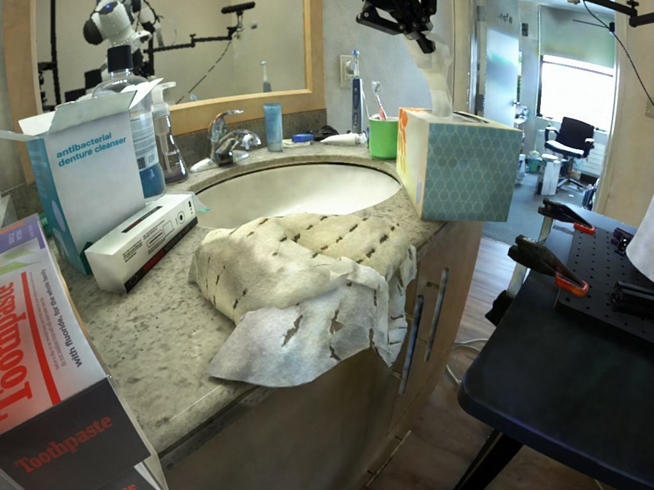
1. distance from camera to the small white box at pixel <165, 230>? Roughly is fine.
32 centimetres
2. Estimate the camera's range to the cabinet at pixel <387, 442>. Roughly is fine.
71 centimetres
3. What's the camera depth reading for the cream patterned cloth at pixel <296, 287>? Roughly is fine.
19 centimetres
4. In the actual world, the white tissue at pixel <439, 87> is how far from the light blue tube at pixel <271, 123>? Roughly is fine.
42 centimetres
